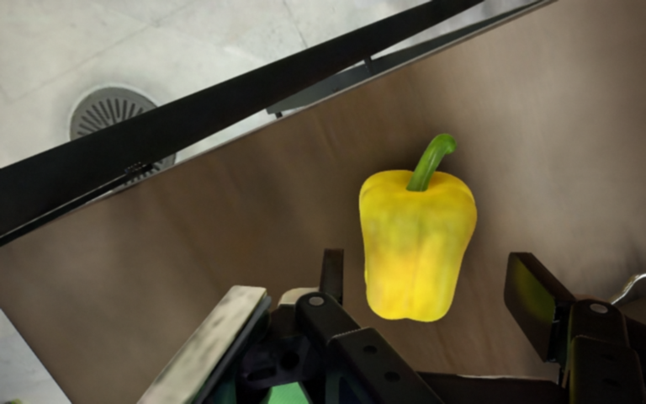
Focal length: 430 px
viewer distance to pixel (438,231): 6.0 inches
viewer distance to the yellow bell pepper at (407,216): 6.1 inches
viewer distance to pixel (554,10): 6.6 inches
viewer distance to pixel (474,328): 8.5 inches
